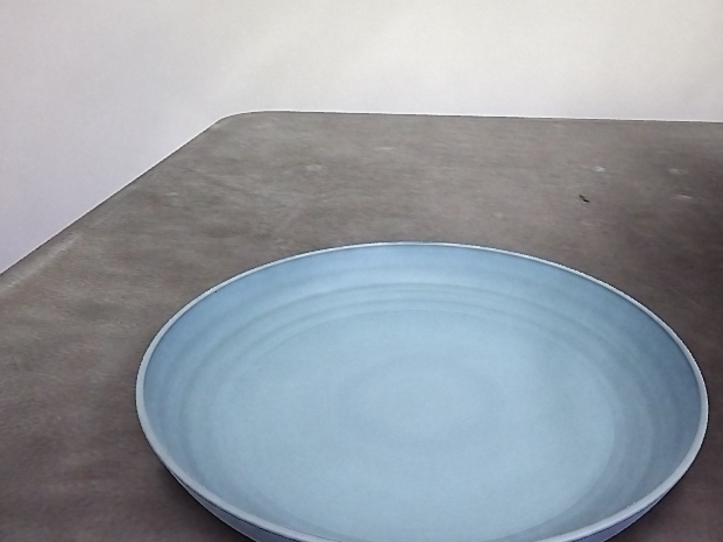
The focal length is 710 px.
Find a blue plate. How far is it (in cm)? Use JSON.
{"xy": [429, 344], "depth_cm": 30.6}
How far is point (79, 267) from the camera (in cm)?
38.5
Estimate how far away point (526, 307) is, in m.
0.330
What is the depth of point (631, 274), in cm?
38.9
